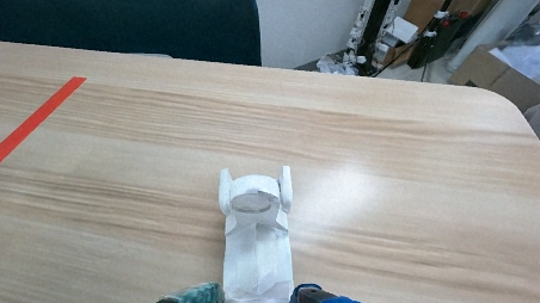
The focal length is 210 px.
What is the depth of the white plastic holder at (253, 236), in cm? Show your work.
Physical size ≈ 3.7 cm
Edge pixels: (224, 253), (290, 250)
Size in the image = sqrt((290 - 224)^2 + (253 - 250)^2) = 66 px
Depth = focal length * physical size / size in the image = 210 * 3.7 / 66 = 11.8 cm
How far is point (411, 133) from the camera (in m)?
0.22
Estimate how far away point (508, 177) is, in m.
0.19
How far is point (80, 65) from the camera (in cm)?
29.2
